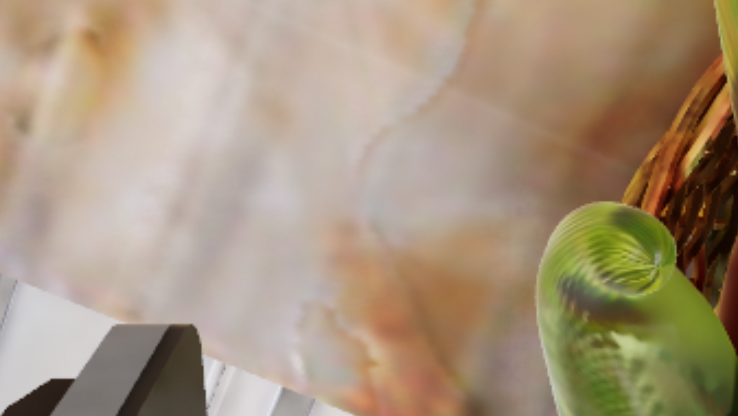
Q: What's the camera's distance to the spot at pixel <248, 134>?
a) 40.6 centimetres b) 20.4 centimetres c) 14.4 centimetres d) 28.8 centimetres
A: d
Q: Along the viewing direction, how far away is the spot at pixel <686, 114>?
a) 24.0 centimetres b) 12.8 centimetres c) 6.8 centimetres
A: a
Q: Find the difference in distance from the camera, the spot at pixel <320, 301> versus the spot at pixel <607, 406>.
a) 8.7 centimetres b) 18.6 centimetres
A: a
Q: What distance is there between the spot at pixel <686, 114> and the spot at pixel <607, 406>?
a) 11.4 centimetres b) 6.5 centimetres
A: b
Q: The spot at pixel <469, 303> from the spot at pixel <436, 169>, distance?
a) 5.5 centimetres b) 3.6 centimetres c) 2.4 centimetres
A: b
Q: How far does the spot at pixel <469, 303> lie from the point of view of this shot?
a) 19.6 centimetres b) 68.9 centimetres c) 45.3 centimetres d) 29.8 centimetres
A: d
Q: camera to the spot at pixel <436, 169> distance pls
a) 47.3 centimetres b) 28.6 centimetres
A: b
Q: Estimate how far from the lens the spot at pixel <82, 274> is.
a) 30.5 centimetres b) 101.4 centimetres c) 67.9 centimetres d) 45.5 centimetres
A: a
